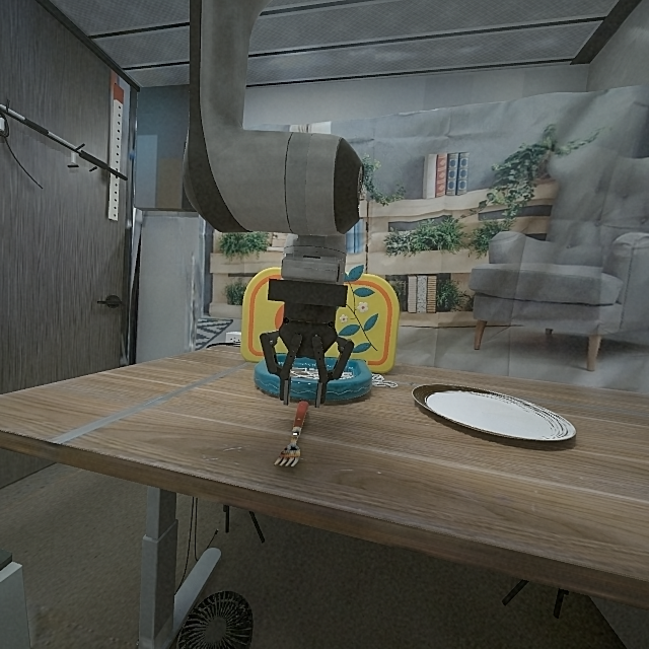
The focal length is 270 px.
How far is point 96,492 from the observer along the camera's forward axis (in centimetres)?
136.3

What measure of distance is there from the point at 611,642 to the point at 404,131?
1.86 m

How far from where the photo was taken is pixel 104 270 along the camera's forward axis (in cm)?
173.7

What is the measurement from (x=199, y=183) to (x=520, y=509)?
44.1 cm

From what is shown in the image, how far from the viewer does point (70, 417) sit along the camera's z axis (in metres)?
0.37

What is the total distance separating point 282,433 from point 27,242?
72.12 inches

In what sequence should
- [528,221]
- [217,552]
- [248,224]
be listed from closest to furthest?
[248,224]
[528,221]
[217,552]

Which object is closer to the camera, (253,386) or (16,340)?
(253,386)

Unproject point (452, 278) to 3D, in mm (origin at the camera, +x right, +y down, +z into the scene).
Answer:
(421, -151, 875)

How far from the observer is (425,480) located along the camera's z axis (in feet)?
0.97

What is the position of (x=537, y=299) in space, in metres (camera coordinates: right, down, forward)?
(0.692, -0.081, 0.864)

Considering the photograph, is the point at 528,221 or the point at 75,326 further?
the point at 75,326

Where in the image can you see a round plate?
(517, 420)

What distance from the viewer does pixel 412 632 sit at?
34.80 inches

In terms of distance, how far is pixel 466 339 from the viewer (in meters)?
0.91

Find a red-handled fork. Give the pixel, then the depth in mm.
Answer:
(301, 413), 417 mm

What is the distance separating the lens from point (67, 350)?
157.1 centimetres

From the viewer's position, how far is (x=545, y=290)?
859 millimetres

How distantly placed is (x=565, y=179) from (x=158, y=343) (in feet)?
7.70
